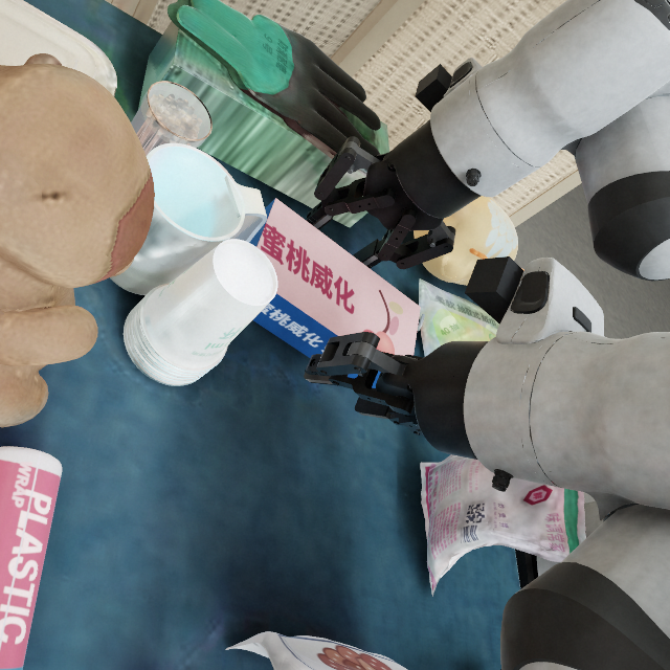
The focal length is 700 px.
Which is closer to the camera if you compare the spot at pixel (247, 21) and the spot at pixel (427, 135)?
spot at pixel (427, 135)
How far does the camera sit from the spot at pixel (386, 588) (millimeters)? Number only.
575
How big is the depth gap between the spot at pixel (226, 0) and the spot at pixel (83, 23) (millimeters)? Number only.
299
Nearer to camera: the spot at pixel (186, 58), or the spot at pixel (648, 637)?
spot at pixel (648, 637)
